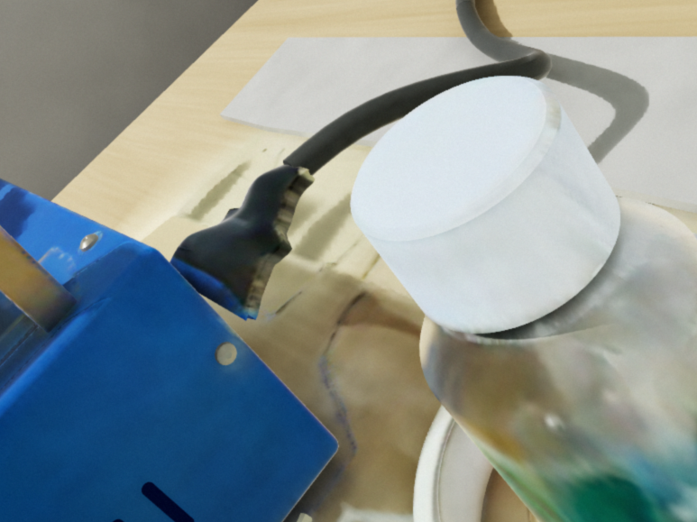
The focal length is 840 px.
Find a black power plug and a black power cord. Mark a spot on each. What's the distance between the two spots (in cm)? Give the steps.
Black power plug: pixel (266, 208), depth ≈ 24.8 cm
Black power cord: pixel (319, 144), depth ≈ 25.3 cm
Difference across the image ≈ 2.5 cm
Depth difference = 25.3 - 24.8 = 0.5 cm
Straight-line distance = √(difference across the image² + depth difference²) = √(2.5² + 0.5²) = 2.5 cm
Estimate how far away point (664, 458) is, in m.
0.122
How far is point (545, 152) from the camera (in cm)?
11.0
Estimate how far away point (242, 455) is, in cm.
22.5
